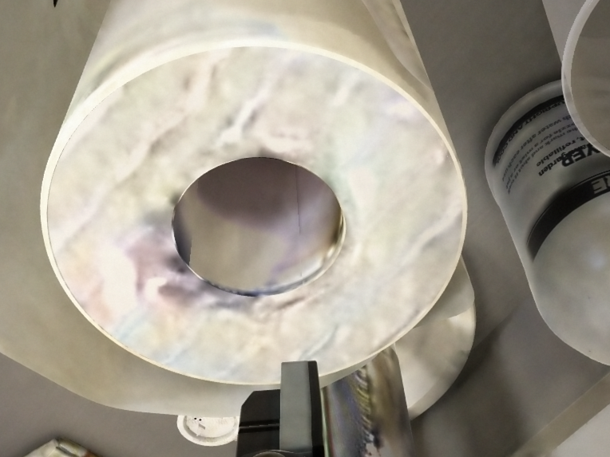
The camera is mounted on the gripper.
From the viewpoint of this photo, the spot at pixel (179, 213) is 8.8 inches away.
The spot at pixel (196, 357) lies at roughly 9.3 inches from the camera.
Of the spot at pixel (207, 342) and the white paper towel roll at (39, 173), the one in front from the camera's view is the spot at pixel (207, 342).
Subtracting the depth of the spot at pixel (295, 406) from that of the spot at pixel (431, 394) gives 19.2 inches.
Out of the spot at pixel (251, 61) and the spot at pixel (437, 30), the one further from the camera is the spot at pixel (437, 30).
